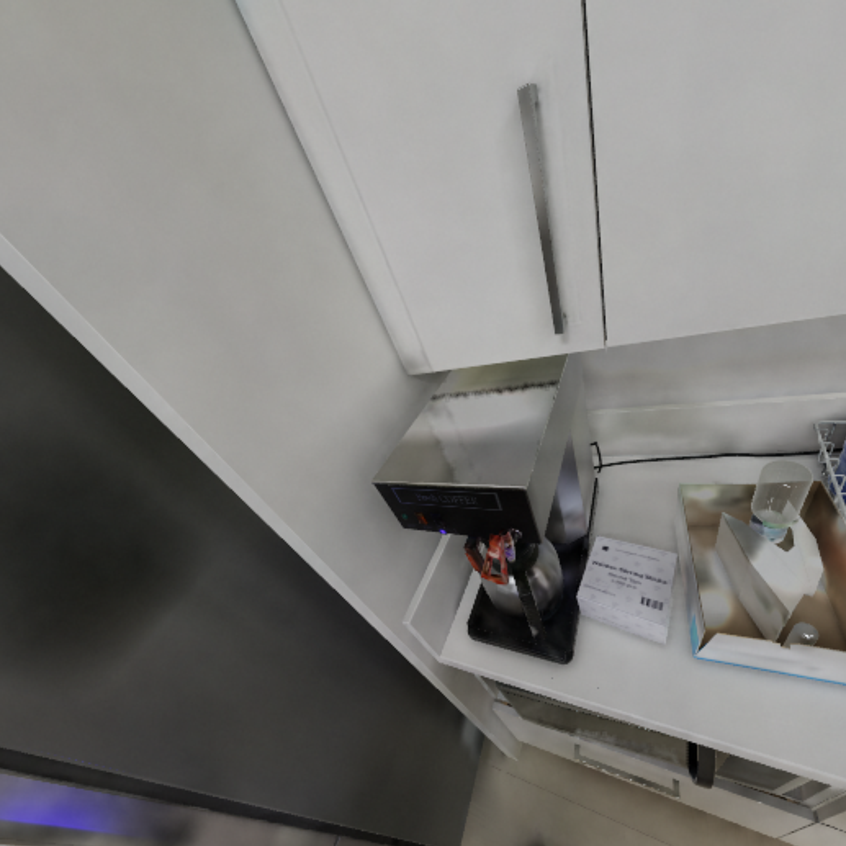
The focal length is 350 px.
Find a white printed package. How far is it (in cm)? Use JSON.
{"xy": [645, 596], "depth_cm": 60.9}
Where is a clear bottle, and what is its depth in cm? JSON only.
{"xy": [776, 493], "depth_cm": 50.8}
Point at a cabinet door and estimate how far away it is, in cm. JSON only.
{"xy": [436, 141], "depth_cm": 38.8}
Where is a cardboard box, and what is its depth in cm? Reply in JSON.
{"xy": [805, 581], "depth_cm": 50.0}
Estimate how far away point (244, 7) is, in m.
0.37
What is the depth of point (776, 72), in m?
0.28
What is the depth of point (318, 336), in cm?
46.2
